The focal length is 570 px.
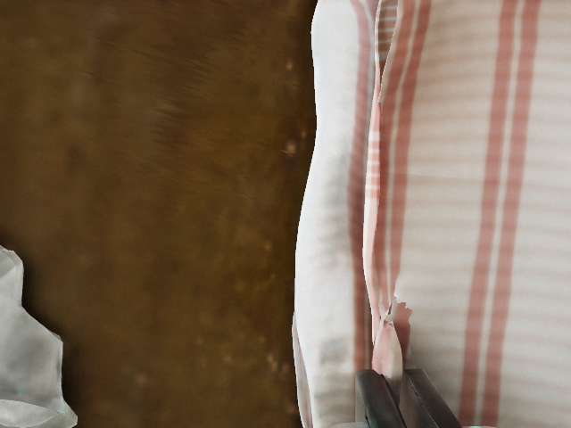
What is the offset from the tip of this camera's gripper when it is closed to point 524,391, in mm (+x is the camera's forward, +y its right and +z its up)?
(3, 39, 2)

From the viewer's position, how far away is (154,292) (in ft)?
0.635

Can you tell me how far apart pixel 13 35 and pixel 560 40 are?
0.163 meters

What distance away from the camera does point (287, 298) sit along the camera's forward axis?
195mm

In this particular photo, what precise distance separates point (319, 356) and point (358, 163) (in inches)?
2.55

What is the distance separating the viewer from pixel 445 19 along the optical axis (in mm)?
158

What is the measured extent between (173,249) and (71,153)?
0.046 metres

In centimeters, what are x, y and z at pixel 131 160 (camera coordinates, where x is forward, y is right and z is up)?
(18.8, -5.1, 1.8)

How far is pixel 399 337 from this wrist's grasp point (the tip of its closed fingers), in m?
0.018

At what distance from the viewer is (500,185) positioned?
0.158 meters

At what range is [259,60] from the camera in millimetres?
185

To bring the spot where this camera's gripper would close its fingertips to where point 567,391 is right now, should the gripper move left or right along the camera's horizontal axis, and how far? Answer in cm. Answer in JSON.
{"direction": "right", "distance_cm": 5.1}

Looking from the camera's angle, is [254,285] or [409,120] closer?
[409,120]

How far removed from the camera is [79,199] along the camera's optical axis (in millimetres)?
189

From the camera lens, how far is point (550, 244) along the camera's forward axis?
6.21 inches

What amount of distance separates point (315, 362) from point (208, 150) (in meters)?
0.079

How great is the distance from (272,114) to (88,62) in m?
0.061

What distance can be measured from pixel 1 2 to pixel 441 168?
5.75 inches

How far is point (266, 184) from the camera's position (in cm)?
19.0

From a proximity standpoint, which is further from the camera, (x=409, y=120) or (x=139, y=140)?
(x=139, y=140)

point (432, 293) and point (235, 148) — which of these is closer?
point (432, 293)

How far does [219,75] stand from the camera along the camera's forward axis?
185 millimetres

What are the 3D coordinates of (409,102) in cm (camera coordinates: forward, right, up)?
(16.2, 3.5, 3.2)

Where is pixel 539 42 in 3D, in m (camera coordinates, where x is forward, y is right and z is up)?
(0.153, 0.068, 0.046)
